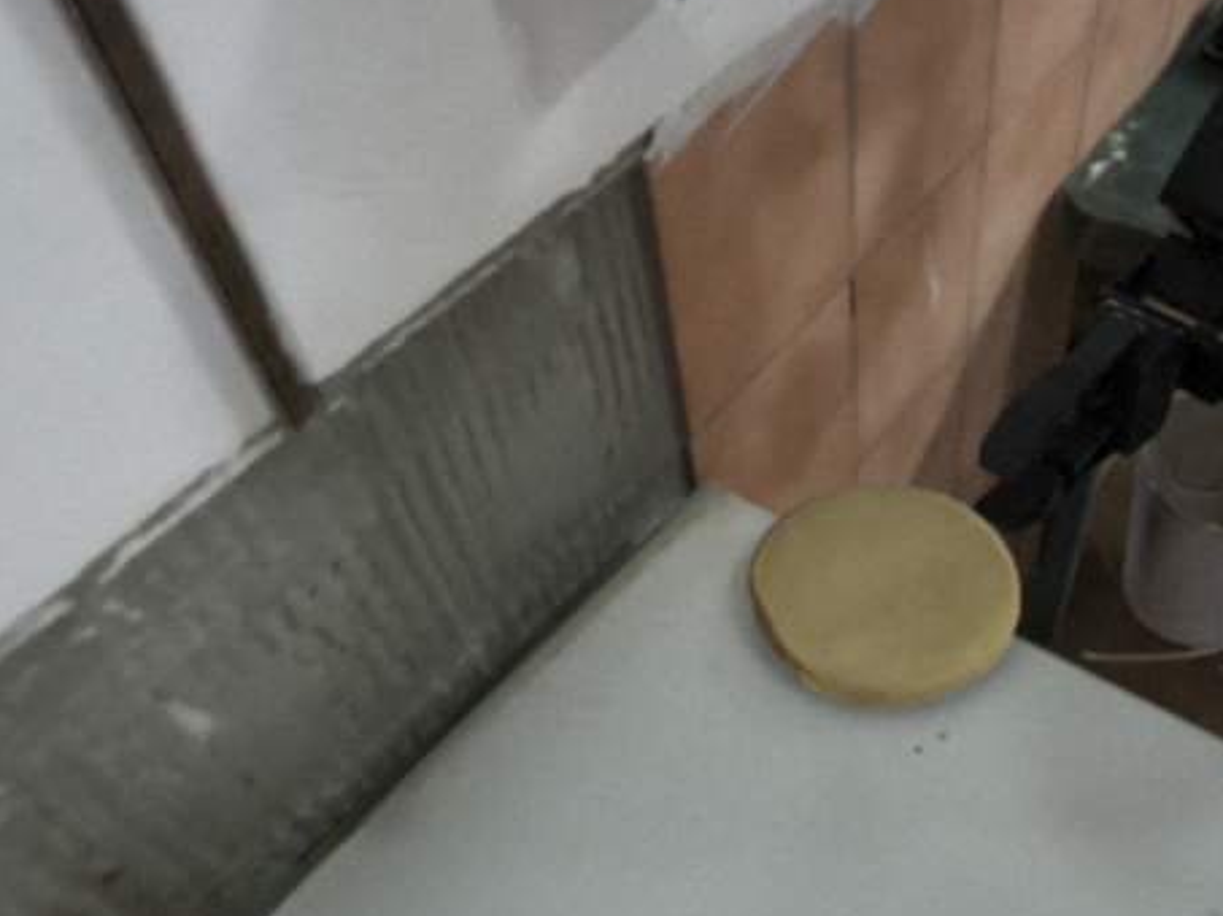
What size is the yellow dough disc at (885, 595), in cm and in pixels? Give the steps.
Real span ≈ 14.6 cm
Endpoints: (750, 595), (1019, 595)
Span in the image = 1019 - 750 = 269 px
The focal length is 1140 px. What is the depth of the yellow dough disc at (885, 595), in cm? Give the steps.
Depth = focal length · real span / span in the image = 1140 · 14.6 / 269 = 61.9 cm
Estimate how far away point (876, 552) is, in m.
0.643
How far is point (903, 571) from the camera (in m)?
0.633
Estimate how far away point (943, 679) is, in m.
0.591
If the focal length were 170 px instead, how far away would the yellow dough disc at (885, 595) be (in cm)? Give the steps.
Depth = focal length · real span / span in the image = 170 · 14.6 / 269 = 9.2 cm
